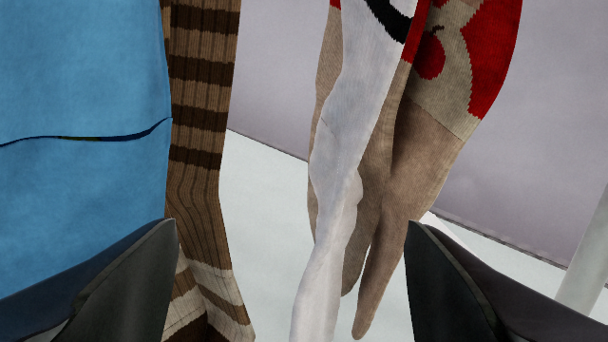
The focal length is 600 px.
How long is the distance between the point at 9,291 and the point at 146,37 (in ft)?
0.352

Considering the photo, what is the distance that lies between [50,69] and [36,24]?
1.5 cm

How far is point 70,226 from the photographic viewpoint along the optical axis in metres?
0.221

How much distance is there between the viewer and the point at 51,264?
0.739ft

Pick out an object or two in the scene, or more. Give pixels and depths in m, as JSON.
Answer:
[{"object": "white sock", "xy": [358, 102], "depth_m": 0.186}]

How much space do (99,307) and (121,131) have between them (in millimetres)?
123

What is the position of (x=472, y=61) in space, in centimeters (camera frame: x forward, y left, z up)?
(22.9, -6.4, 4.2)

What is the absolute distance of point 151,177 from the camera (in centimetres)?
23.6

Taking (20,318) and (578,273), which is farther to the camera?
(578,273)

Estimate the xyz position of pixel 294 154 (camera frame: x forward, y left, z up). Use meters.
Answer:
(0.722, 0.011, 0.020)

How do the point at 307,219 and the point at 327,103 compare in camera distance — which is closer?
the point at 327,103

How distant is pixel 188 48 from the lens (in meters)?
0.294

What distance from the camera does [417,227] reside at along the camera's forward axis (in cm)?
13.8

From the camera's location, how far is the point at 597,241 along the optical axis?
14.57 inches

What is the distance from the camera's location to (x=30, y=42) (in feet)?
0.616

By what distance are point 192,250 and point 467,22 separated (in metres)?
0.208

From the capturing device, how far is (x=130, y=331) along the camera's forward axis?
118 millimetres

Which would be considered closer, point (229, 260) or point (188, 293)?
point (229, 260)
